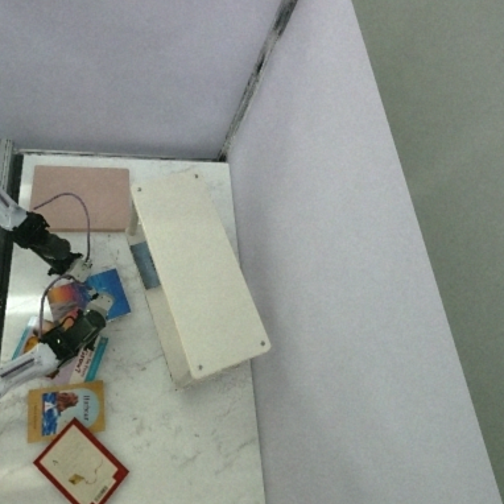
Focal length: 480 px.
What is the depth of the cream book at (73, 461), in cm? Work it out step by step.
Actual span: about 19.9 cm
Endpoints: (52, 440), (109, 496)
Span in pixels = sqrt((109 - 52)^2 + (496 - 440)^2) = 80 px
Distance from the camera = focal length * actual span / span in pixels = 480 * 19.9 / 80 = 119.4 cm
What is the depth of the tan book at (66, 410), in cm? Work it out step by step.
Actual span: about 19.2 cm
Endpoints: (27, 416), (103, 406)
Span in pixels = sqrt((103 - 27)^2 + (416 - 406)^2) = 77 px
Distance from the camera = focal length * actual span / span in pixels = 480 * 19.2 / 77 = 119.7 cm
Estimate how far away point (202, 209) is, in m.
1.240
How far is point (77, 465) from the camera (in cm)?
120.0
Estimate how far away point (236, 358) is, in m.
1.082
